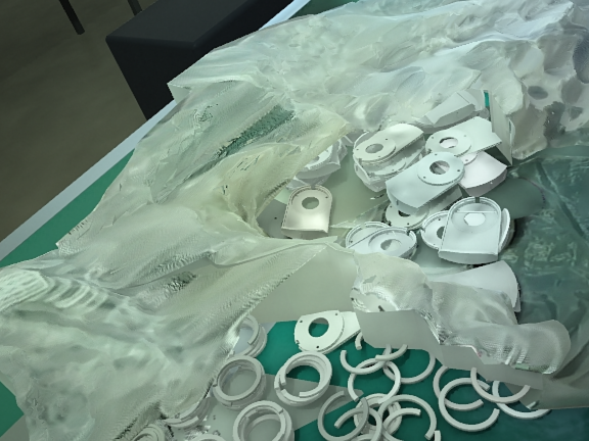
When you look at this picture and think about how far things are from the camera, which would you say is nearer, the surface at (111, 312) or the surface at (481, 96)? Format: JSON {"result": "surface at (111, 312)"}
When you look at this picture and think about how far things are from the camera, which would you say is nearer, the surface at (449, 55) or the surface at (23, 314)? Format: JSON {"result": "surface at (23, 314)"}
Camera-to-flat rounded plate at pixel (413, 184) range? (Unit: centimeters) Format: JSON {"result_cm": 68.4}
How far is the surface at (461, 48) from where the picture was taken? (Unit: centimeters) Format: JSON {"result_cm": 69.9}
